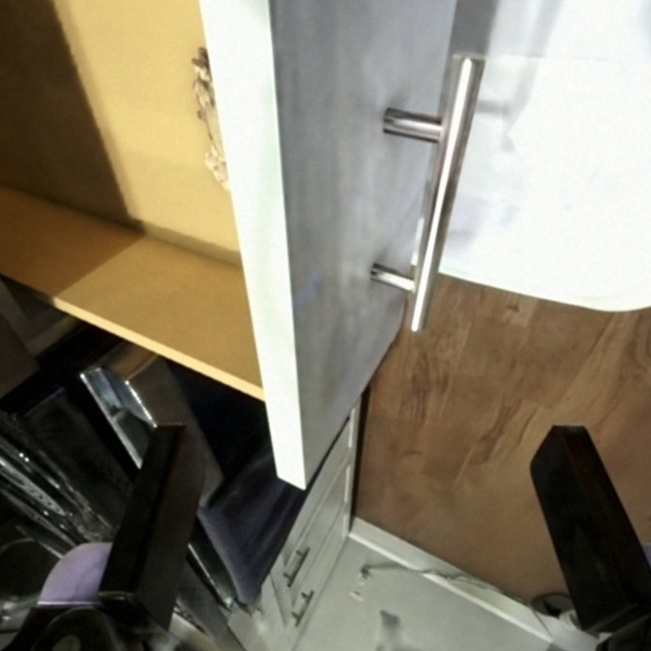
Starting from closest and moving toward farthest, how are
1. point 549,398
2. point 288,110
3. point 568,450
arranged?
point 568,450
point 288,110
point 549,398

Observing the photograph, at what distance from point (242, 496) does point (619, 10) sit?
22.33 inches

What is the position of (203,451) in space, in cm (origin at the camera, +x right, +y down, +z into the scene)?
(-12.7, 13.4, 43.9)

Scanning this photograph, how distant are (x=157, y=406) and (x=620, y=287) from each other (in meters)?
0.419

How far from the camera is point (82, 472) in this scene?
1.208 feet

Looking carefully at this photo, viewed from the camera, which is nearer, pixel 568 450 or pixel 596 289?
pixel 568 450

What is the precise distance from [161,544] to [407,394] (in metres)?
1.475

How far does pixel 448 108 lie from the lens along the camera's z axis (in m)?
0.156

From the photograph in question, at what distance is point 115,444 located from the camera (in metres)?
0.426

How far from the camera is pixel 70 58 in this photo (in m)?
0.310

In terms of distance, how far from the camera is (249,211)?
0.133 m

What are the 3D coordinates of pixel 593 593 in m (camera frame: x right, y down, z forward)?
(0.053, 0.053, 0.079)

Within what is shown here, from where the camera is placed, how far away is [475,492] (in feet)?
5.486

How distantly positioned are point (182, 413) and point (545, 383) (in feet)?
3.619

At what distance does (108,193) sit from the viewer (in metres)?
0.384

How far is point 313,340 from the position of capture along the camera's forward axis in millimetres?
181

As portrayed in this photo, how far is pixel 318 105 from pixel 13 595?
1.292 metres

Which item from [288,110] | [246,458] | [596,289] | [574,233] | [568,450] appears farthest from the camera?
[246,458]

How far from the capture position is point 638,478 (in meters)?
1.227

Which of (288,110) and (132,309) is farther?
(132,309)

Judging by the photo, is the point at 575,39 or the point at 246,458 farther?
the point at 246,458

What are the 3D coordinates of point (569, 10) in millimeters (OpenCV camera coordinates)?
(156, -200, 271)

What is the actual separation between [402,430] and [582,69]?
1500 mm
